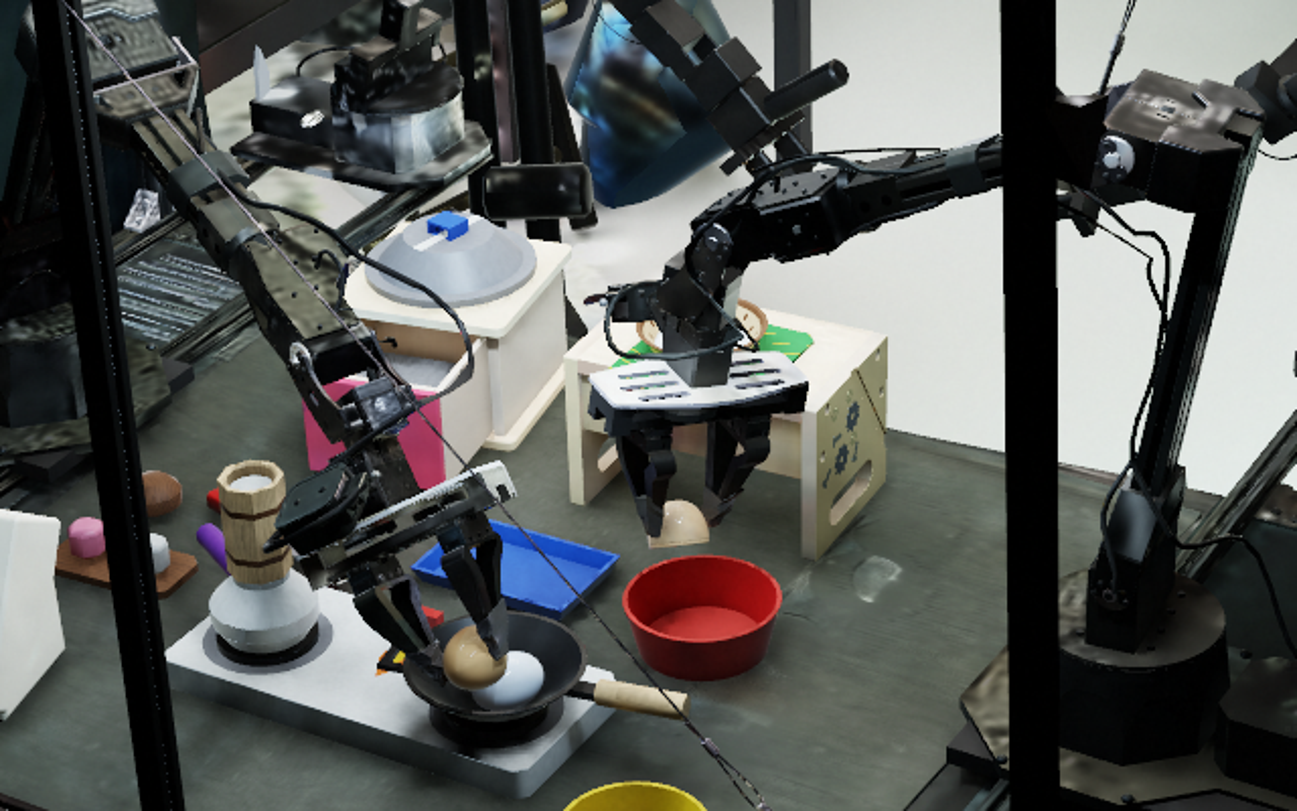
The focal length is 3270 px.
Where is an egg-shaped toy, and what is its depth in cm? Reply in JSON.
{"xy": [459, 655], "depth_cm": 211.4}
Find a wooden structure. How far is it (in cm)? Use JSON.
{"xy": [807, 451], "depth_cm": 236.4}
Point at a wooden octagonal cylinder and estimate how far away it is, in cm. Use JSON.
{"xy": [248, 524], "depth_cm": 222.9}
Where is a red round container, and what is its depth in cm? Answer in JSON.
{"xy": [722, 627], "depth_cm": 232.9}
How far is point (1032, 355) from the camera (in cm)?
156.1
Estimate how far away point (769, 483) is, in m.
2.508
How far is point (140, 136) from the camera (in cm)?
224.0
